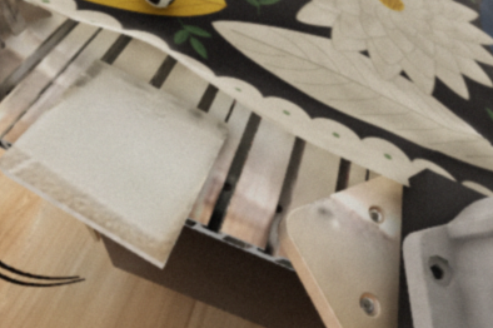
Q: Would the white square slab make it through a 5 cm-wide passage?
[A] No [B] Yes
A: [A] No
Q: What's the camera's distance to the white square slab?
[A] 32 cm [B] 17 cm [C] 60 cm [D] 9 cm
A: [B] 17 cm
